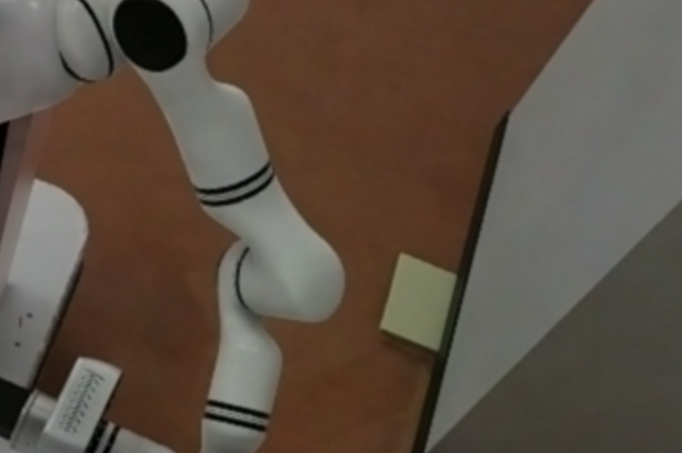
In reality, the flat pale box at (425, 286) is 0.12 m wide.
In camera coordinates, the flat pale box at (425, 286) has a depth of 2.67 m.
